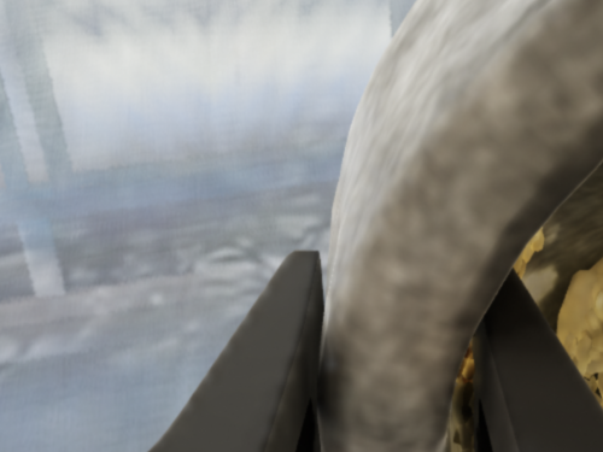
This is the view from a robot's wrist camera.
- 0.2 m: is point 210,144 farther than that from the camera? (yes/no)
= yes
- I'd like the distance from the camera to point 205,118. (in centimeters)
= 36.2
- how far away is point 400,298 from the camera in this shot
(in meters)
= 0.081
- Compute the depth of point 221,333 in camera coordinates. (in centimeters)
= 27.6
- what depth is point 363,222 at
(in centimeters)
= 8.4
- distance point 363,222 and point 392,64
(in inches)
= 0.9
